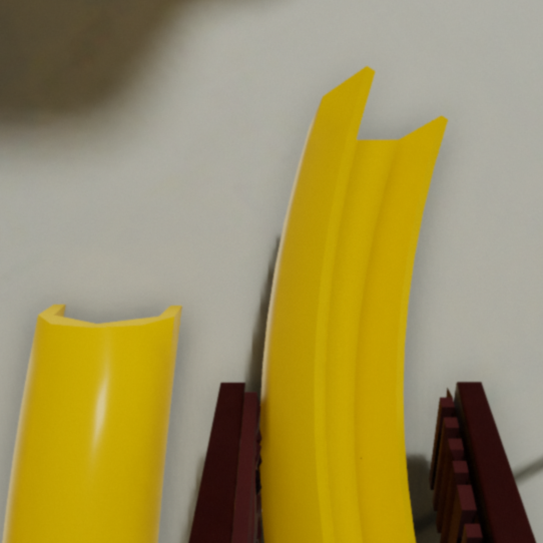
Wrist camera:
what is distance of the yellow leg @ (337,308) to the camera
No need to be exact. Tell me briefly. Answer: Around 14 cm.
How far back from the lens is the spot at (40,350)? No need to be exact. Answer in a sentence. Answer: I'd estimate 14 cm.
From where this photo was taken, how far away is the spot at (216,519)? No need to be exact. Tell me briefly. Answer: Approximately 11 cm.
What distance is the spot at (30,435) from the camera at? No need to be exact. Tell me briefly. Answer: Maybe 13 cm.
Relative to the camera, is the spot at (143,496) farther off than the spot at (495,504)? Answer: Yes.
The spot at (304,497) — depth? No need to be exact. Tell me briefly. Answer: Roughly 11 cm.
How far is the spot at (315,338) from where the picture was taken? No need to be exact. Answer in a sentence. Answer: That's 12 cm.
